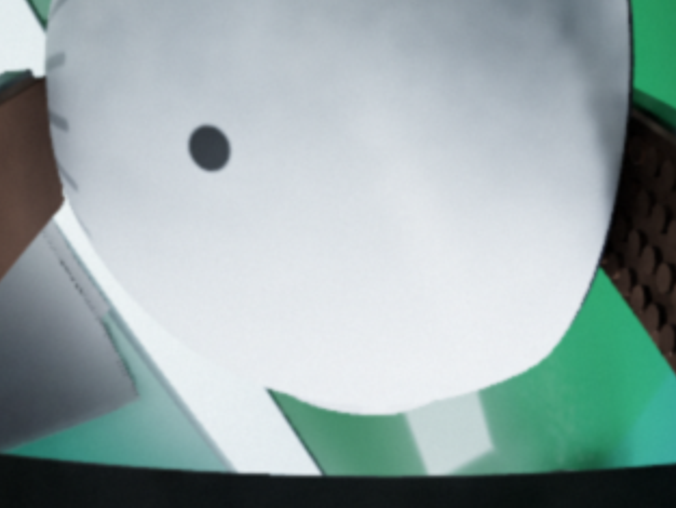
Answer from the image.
Could you estimate how far pixel column 435, row 241 is from the camera? Reply in plain English.
Answer:
In camera coordinates, pixel column 435, row 241 has a depth of 2.7 in.
Could you estimate how far pixel column 83, row 68 is from the camera? Reply in plain English.
Answer:
In camera coordinates, pixel column 83, row 68 has a depth of 2.9 in.
Could you estimate how far pixel column 156, row 24 is from the camera? Reply in plain English.
Answer:
In camera coordinates, pixel column 156, row 24 has a depth of 2.6 in.
Could you estimate how far pixel column 445, row 150 is from the camera? Reply in plain English.
Answer:
In camera coordinates, pixel column 445, row 150 has a depth of 2.5 in.
Could you estimate how far pixel column 379, row 249 is from the camera? Reply in plain English.
Answer:
In camera coordinates, pixel column 379, row 249 has a depth of 2.7 in.
Could you estimate how far pixel column 558, row 463 is from the camera? Reply in plain English.
Answer:
In camera coordinates, pixel column 558, row 463 has a depth of 16.7 in.
How far apart are pixel column 83, row 68 and pixel column 68, row 251 in real space, point to point? Reply in plain English.
Answer:
In the real scene, pixel column 83, row 68 and pixel column 68, row 251 are separated by 7.7 in, point to point.
What's the distance to pixel column 68, row 251 from the camera position? Reply in plain English.
Answer:
The picture puts pixel column 68, row 251 at a depth of 10.0 in.
